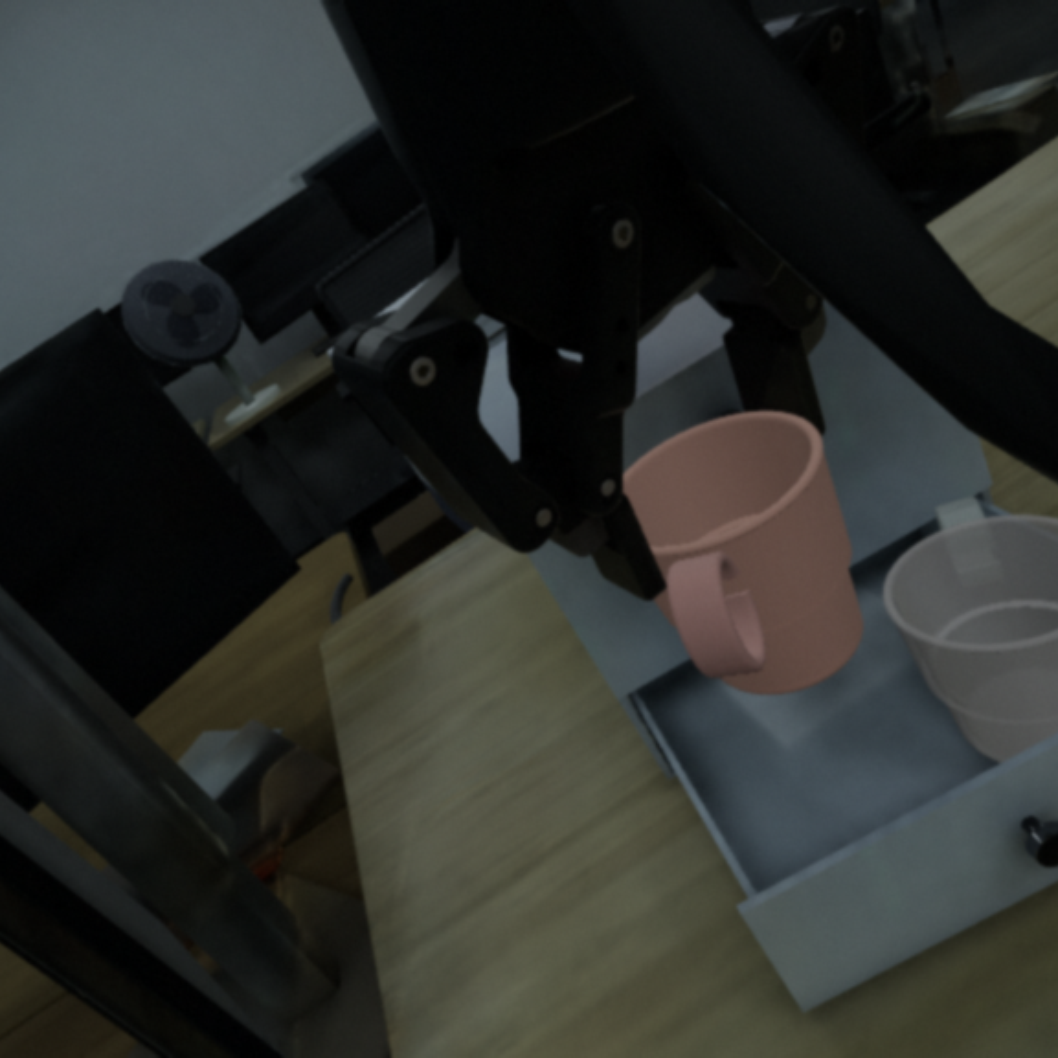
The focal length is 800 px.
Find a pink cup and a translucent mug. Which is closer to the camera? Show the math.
Pink cup: at (706, 487), depth ≈ 25.3 cm
Translucent mug: at (998, 636), depth ≈ 28.6 cm
Comparison: 25.3 < 28.6
Answer: pink cup
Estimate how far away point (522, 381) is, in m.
0.193
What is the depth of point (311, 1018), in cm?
55.1
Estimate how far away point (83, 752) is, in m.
0.463
